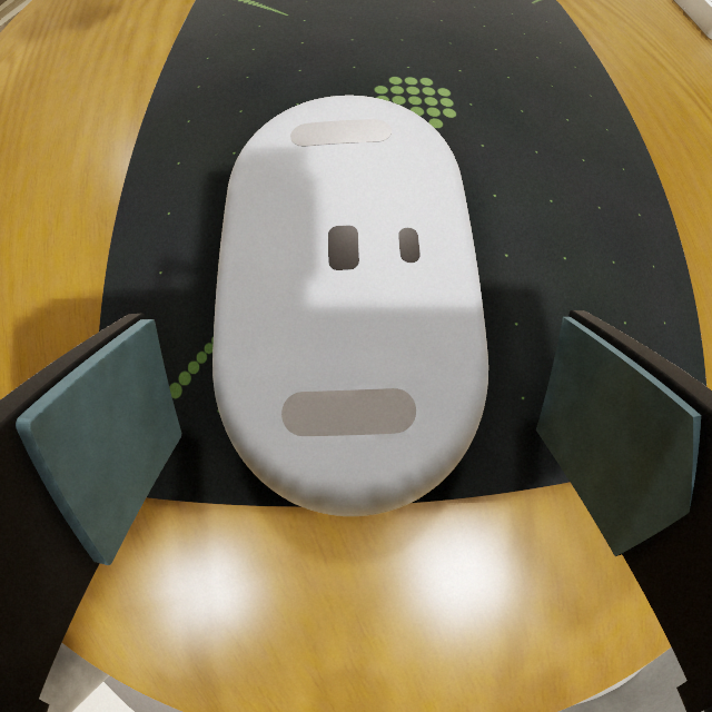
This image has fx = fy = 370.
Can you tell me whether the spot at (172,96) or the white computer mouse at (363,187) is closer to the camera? The white computer mouse at (363,187) is in front.
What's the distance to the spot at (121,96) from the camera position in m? Close to 0.112m.
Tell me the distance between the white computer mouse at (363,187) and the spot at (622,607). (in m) 0.152m or so.
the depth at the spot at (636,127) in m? 0.105m, roughly.
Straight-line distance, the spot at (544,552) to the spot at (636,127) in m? Roughly 0.170m.
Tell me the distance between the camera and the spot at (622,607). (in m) That's 0.083m.
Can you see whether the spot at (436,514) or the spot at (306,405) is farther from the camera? The spot at (436,514) is the farther one.
